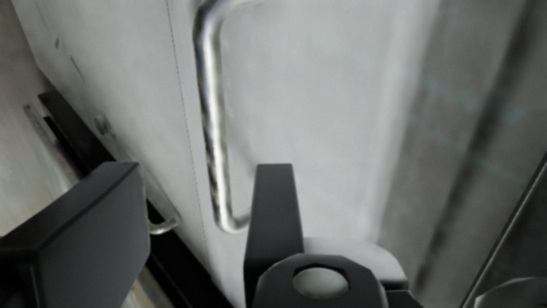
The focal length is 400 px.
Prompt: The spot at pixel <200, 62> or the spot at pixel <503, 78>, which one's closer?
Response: The spot at pixel <503, 78>

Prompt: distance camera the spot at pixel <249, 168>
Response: 0.201 metres

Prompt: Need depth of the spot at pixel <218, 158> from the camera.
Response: 0.144 metres

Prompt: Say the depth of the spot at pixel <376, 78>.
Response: 0.114 metres

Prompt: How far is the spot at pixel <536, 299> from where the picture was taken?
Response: 0.033 metres

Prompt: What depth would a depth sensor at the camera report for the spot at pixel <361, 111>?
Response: 0.124 metres

